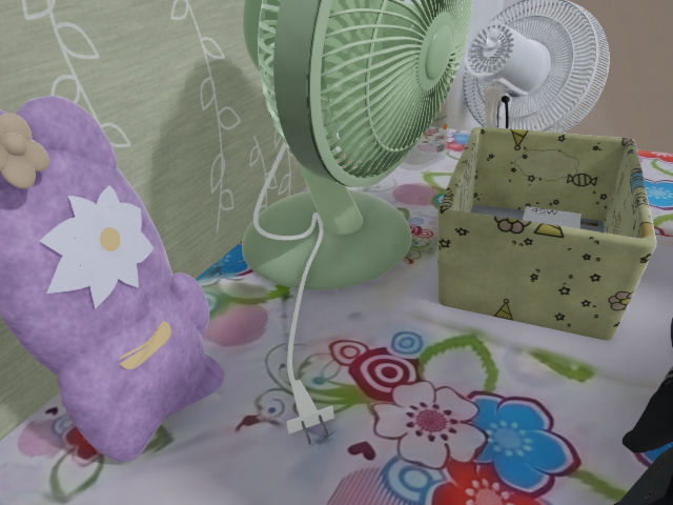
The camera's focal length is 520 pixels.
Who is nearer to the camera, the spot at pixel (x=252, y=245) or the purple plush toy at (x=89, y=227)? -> The purple plush toy at (x=89, y=227).
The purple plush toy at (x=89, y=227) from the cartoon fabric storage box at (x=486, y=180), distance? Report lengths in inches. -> Approximately 17.1 in.
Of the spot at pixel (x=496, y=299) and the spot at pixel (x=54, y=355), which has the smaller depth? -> The spot at pixel (x=54, y=355).
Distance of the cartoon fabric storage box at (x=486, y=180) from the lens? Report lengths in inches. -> Approximately 23.4 in.
